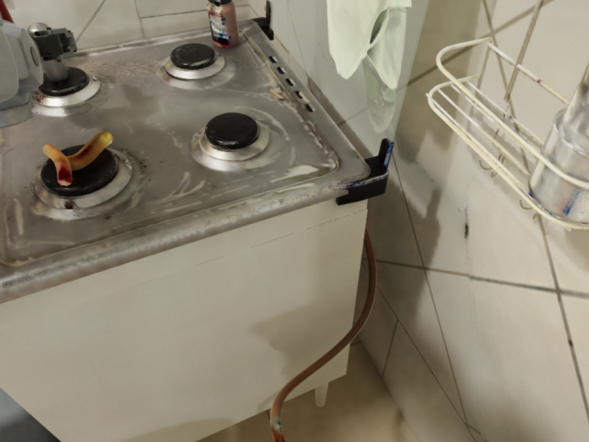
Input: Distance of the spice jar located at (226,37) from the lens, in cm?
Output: ~89.7 cm
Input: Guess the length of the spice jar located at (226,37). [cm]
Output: ~7.7 cm
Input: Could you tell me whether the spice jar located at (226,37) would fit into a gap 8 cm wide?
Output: Yes
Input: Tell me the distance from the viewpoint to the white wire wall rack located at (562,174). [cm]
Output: ~43.1 cm
